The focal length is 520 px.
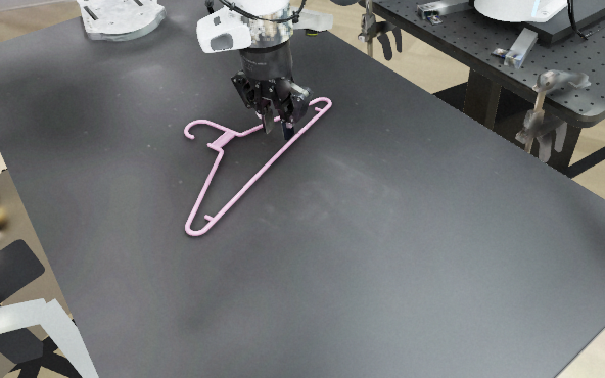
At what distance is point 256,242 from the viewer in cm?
77.4

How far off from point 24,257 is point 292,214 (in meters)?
0.472

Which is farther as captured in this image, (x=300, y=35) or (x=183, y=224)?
(x=300, y=35)

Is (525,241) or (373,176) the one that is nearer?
(525,241)

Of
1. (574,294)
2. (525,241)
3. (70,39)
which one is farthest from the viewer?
(70,39)

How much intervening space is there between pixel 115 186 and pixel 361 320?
1.560 feet

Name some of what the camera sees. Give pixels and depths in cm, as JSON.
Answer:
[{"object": "silver-grey metal plate", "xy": [137, 24], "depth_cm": 125.2}, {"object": "pink clothes hanger", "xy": [230, 134], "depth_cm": 94.8}]

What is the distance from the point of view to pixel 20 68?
1.191 meters

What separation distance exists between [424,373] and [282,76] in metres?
0.441

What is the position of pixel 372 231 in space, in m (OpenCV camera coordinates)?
(0.104, 0.062, 0.766)

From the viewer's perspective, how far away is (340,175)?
0.855m

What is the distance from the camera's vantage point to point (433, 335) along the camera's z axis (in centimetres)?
64.1

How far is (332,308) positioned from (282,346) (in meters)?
0.081

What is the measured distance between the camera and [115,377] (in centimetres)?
65.2

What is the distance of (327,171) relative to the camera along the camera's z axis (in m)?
0.865

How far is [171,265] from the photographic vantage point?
76.2cm

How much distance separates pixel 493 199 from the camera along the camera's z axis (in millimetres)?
784

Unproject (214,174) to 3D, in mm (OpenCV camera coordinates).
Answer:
(-147, -26, 887)
